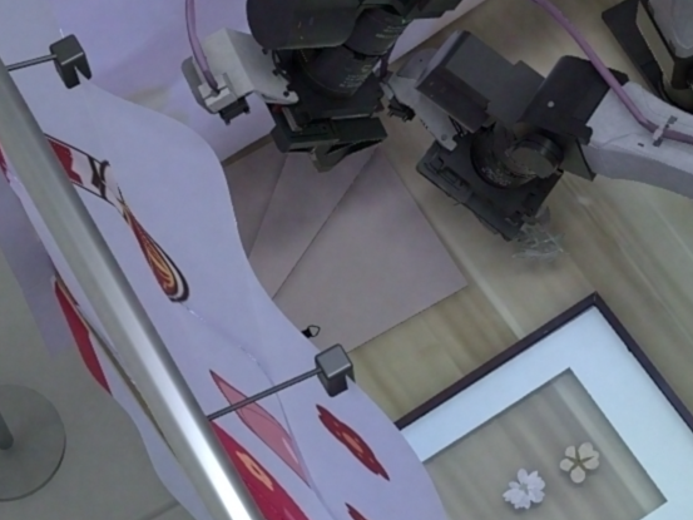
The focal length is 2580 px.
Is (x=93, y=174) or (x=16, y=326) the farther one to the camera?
(x=16, y=326)

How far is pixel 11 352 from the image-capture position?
119.74 inches

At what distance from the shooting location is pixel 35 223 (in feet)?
6.62

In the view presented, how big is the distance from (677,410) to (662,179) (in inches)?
12.98

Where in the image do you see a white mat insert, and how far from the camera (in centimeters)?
(687, 476), 215.0 centimeters

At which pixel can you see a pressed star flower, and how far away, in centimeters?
(575,460), 215.9 centimeters

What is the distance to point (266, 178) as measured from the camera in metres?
2.29

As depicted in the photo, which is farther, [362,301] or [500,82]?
[362,301]

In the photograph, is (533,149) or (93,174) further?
(533,149)

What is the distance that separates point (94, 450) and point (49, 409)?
7.2cm

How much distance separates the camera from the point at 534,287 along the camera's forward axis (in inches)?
88.35

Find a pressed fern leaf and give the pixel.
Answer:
(552, 256)

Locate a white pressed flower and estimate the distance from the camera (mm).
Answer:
(528, 485), 2153 mm

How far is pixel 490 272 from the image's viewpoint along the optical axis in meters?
2.25

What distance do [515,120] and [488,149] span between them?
0.08 metres

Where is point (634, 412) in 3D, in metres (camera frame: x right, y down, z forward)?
(0.243, 0.129, 2.174)

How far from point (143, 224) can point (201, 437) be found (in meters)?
0.27

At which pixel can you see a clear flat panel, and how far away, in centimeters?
(562,518), 214.3 centimeters

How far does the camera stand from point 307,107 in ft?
6.35

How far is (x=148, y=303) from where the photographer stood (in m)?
1.61

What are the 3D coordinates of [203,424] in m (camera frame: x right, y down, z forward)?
(-0.062, 0.071, 1.123)

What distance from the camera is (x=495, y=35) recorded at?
234.1cm
